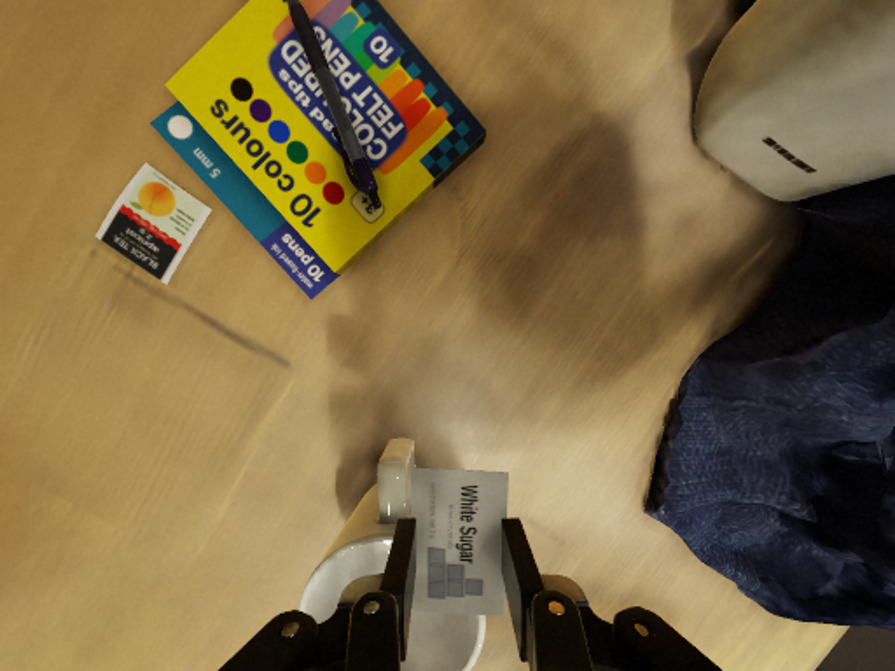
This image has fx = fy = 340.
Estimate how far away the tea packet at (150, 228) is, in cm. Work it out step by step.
Actual span ≈ 6.2 cm
Edges: (130, 260), (178, 187)
Apparent span = √((178 − 130)² + (260 − 187)²) = 87 px
Depth = focal length × actual span ÷ apparent span = 340 × 6.2 ÷ 87 = 24.2 cm
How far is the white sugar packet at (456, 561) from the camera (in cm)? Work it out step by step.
Actual span ≈ 5.6 cm
Edges: (455, 613), (460, 470)
Apparent span = √((460 − 455)² + (613 − 470)²) = 143 px
Depth = focal length × actual span ÷ apparent span = 340 × 5.6 ÷ 143 = 13.3 cm
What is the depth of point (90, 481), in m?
0.255
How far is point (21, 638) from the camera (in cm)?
26.4
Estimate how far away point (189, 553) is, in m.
0.261
